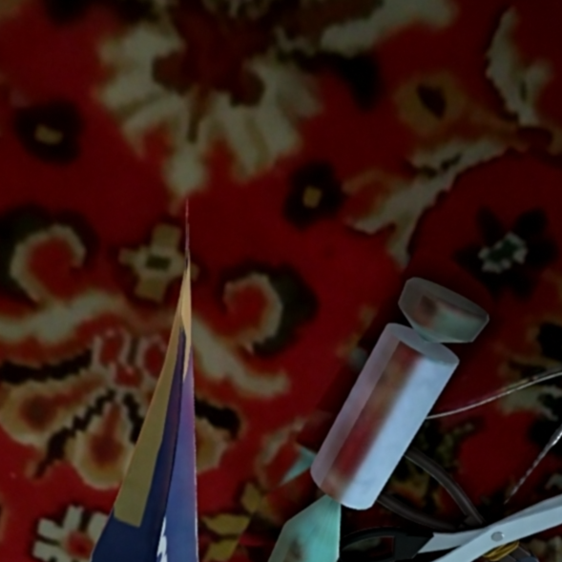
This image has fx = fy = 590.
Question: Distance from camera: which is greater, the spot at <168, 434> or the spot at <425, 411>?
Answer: The spot at <425, 411>

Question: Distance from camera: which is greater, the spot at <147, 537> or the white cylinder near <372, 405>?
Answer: The white cylinder near <372, 405>

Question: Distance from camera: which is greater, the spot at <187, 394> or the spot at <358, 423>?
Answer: The spot at <358, 423>

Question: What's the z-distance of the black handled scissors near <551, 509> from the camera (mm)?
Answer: 279 mm

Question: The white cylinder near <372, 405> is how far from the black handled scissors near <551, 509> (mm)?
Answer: 111 mm

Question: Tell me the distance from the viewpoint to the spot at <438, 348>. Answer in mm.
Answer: 251 mm

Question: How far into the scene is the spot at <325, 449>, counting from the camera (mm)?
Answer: 259 mm

